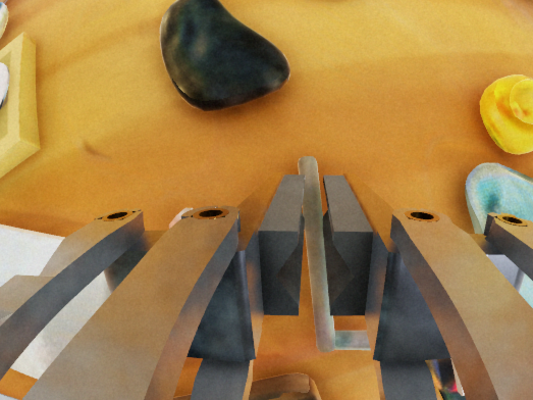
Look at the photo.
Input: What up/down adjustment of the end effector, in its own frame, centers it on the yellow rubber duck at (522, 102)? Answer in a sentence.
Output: In the tool frame, the vertical correction needed to align with the yellow rubber duck at (522, 102) is 48mm up.
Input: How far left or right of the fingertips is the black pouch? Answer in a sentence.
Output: I'd say 58mm to the left.
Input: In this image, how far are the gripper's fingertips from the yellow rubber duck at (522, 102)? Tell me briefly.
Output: 113mm from the fingertips.
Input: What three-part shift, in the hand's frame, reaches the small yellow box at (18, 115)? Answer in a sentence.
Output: That's 165mm to the left, 53mm up and 16mm forward.
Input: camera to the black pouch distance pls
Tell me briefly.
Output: Approximately 123mm.
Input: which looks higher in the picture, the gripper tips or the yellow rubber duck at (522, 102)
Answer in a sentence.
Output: In the picture, the yellow rubber duck at (522, 102) appears higher than the gripper tips.
